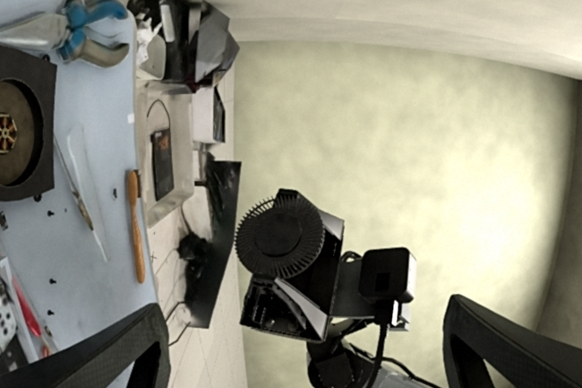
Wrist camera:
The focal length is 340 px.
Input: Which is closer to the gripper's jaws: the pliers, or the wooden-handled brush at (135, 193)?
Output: pliers
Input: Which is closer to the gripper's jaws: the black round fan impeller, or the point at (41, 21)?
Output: black round fan impeller
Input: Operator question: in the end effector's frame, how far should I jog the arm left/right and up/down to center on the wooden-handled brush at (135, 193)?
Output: left by 16.4 cm; down by 4.9 cm
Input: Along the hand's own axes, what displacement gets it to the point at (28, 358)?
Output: left by 14.8 cm; down by 5.7 cm; forward by 1.1 cm
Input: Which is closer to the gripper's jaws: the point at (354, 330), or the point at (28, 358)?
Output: point at (28, 358)
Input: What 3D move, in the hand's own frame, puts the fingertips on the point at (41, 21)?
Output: left by 16.2 cm; up by 11.3 cm; forward by 11.1 cm
